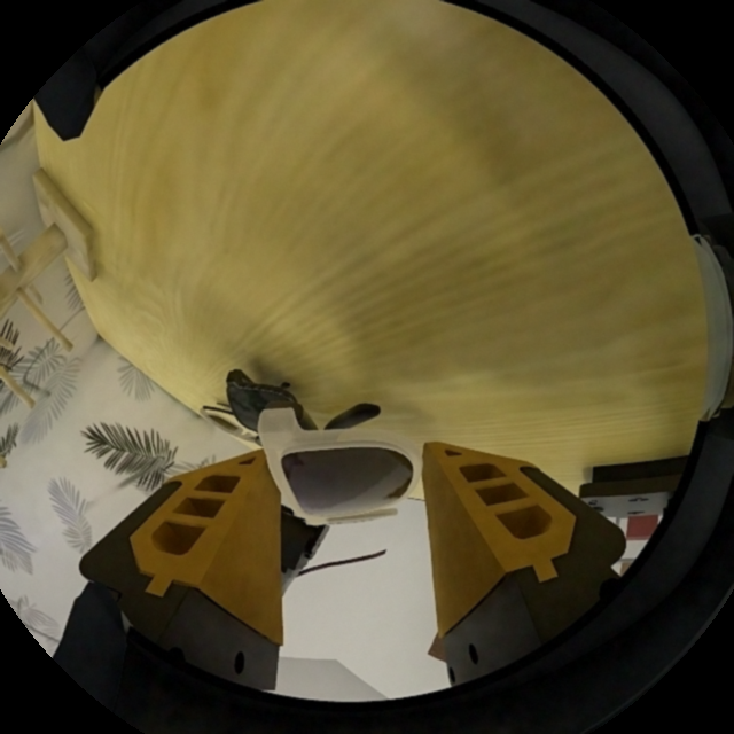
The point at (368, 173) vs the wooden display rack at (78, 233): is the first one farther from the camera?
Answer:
No
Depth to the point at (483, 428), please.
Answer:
16.3 centimeters
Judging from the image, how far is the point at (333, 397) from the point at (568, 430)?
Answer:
15.2 centimeters
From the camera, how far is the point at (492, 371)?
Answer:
11.9 centimeters
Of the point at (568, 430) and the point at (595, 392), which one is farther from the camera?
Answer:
The point at (568, 430)
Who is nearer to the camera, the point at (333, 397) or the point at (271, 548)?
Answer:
The point at (271, 548)
